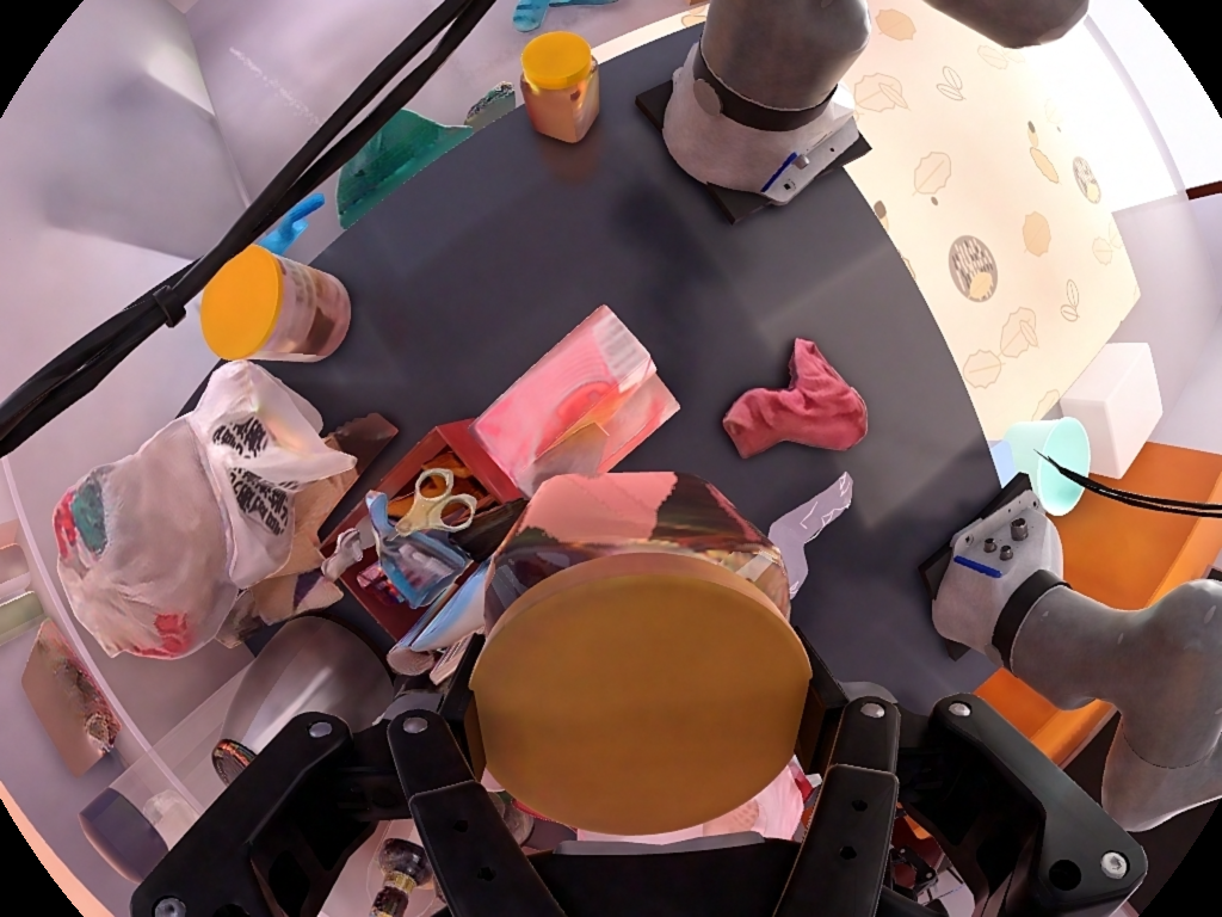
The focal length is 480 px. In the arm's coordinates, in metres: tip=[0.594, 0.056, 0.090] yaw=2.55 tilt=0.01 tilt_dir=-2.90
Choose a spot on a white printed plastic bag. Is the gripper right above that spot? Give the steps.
White printed plastic bag: at (246, 401)
Spot straight below the gripper: (634, 629)
Error right in the picture ≈ -0.352 m
Error up in the picture ≈ 0.073 m
Picture right, in the arm's axes = (cos(yaw), sin(yaw)) = (cos(2.55), sin(2.55)) = (-0.830, 0.558)
Picture up, in the arm's axes = (-sin(yaw), cos(yaw)) = (-0.558, -0.830)
Move = error right × picture right + error up × picture up = -0.352 × (-0.830, 0.558) + 0.073 × (-0.558, -0.830) = (0.251, -0.257) m
Target = tip + move = (0.594, 0.056) + (0.251, -0.257) = (0.845, -0.201) m
Distance to move = √(0.251² + (-0.257)²) = 0.359 m
Lined up (within 0.02 m)? 0.359 ≥ 0.02, so no
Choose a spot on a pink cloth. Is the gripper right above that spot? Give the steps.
Pink cloth: at (834, 405)
Spot straight below the gripper: (634, 629)
Error right in the picture ≈ 0.207 m
Error up in the picture ≈ 0.062 m
Picture right, in the arm's axes = (cos(yaw), sin(yaw)) = (cos(2.55), sin(2.55)) = (-0.830, 0.558)
Picture up, in the arm's axes = (-sin(yaw), cos(yaw)) = (-0.558, -0.830)
Move = error right × picture right + error up × picture up = 0.207 × (-0.830, 0.558) + 0.062 × (-0.558, -0.830) = (-0.206, 0.064) m
Target = tip + move = (0.594, 0.056) + (-0.206, 0.064) = (0.388, 0.120) m
Distance to move = √((-0.206)² + 0.064²) = 0.216 m
Lined up (within 0.02 m)? 0.216 ≥ 0.02, so no
